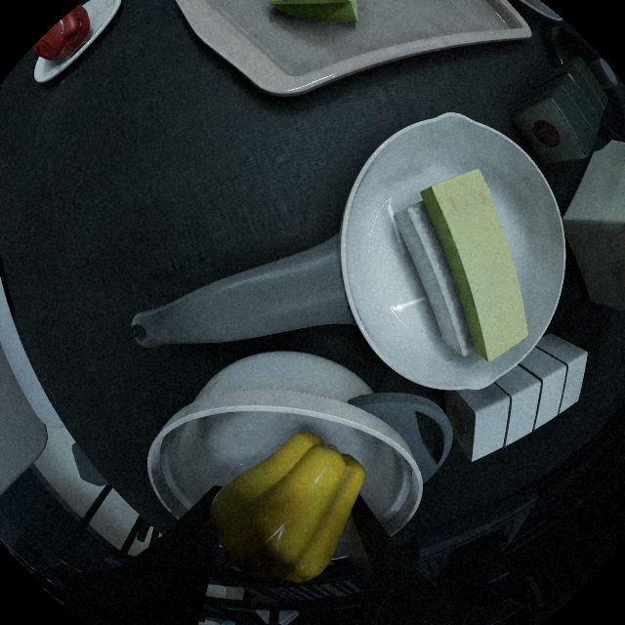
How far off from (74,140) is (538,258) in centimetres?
29.1

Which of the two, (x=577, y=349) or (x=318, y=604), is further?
(x=318, y=604)

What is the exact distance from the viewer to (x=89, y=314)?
5.05 inches

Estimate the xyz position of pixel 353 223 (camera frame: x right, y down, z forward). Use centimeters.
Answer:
(1.7, -3.8, 10.8)

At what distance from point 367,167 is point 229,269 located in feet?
0.255

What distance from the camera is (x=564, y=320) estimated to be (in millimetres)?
129

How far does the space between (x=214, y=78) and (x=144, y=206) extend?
3.12 inches

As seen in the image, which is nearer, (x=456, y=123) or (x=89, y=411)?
(x=456, y=123)

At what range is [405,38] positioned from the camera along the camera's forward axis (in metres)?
0.085

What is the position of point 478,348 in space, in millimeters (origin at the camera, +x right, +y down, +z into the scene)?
(72, 15, 99)

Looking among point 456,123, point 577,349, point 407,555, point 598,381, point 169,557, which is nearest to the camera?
point 169,557

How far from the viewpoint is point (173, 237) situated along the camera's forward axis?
118mm

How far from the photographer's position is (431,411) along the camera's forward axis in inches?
3.29

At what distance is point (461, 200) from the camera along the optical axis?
7.9 cm

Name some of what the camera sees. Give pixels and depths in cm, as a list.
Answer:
- white block [519, 378]: 10.8 cm

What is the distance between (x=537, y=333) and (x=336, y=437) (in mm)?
125

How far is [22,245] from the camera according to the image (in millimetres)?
114

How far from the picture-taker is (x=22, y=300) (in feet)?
0.412
